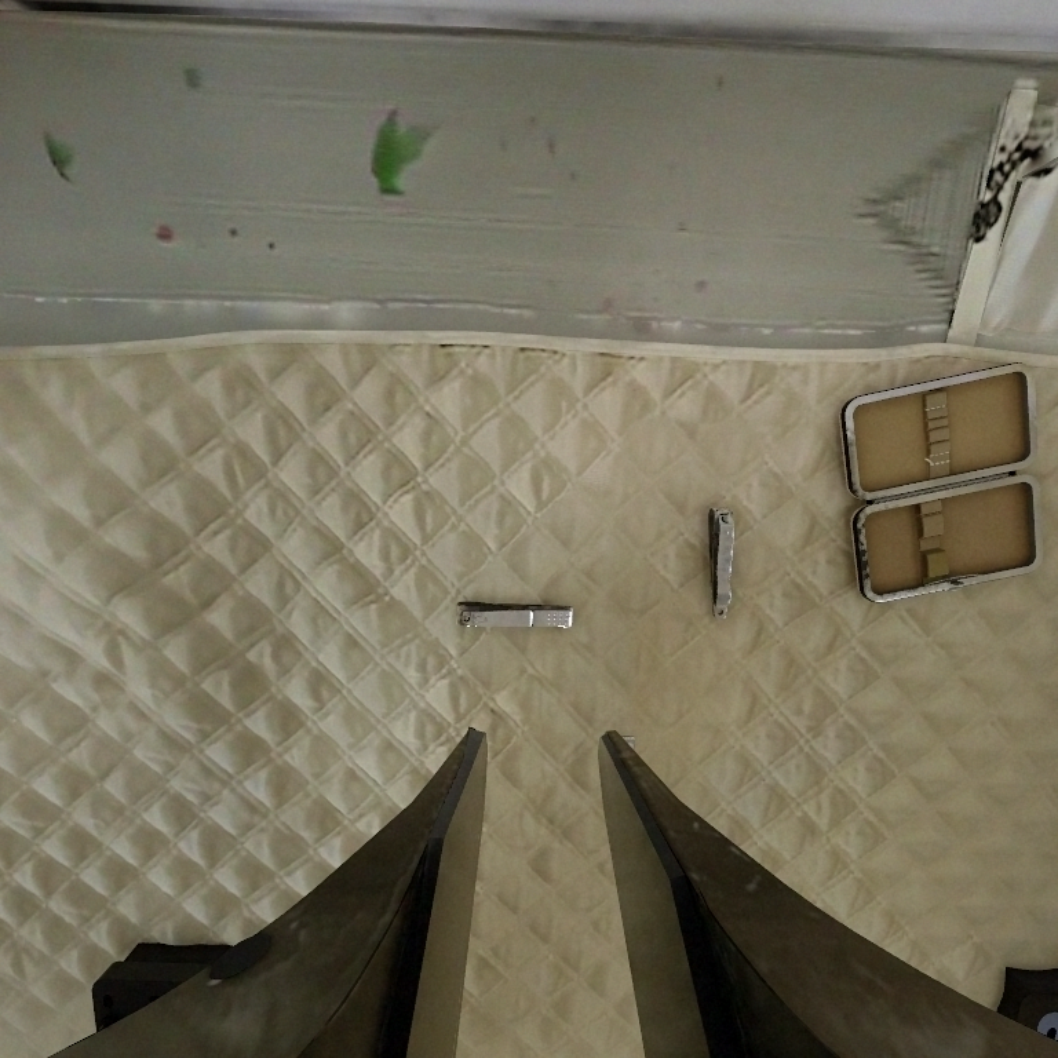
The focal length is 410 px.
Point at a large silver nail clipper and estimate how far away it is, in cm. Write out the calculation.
Location: (507, 616)
Opposite edges: (456, 613), (572, 613)
Apparent size = 572 − 456 = 116 px
Real size ≈ 7.2 cm
Depth = focal length × real size ÷ apparent size = 410 × 7.2 ÷ 116 = 25.4 cm
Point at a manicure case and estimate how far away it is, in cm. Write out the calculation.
Location: (969, 499)
Opposite edges: (934, 380), (957, 589)
Apparent size = √((957 − 934)² + (589 − 380)²) = 210 px
Real size ≈ 12.3 cm
Depth = focal length × real size ÷ apparent size = 410 × 12.3 ÷ 210 = 24.0 cm
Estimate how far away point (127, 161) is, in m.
0.239
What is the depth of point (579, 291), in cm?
24.8
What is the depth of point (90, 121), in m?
0.236
